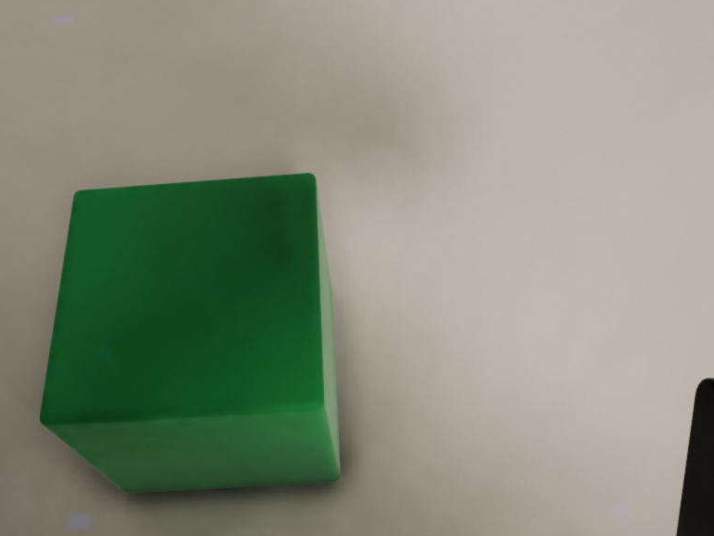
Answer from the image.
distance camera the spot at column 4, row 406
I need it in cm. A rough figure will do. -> 19 centimeters from the camera.
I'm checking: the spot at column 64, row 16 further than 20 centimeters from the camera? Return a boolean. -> True
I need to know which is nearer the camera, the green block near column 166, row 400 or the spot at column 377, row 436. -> The green block near column 166, row 400 is the nearer one.
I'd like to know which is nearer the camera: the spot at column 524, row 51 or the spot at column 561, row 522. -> The spot at column 561, row 522, I think.
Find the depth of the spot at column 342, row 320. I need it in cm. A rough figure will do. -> It's 19 centimeters away.
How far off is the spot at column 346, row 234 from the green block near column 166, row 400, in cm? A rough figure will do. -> About 9 centimeters apart.
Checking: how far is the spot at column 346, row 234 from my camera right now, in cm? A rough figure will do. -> Approximately 21 centimeters.
